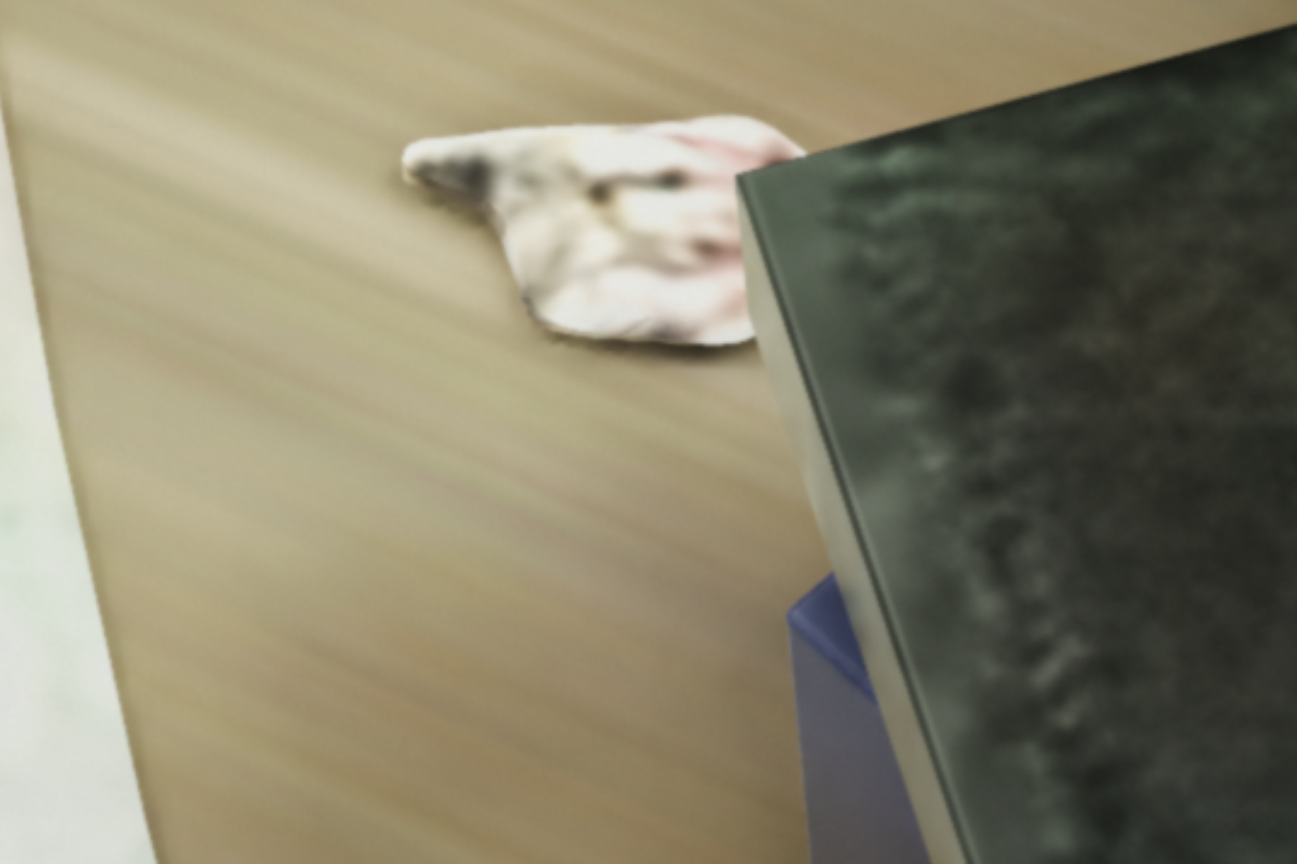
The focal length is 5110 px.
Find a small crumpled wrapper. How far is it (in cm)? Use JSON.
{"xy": [642, 202], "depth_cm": 49.7}
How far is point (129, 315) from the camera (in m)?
0.504
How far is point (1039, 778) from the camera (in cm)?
35.9
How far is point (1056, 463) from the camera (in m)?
0.371
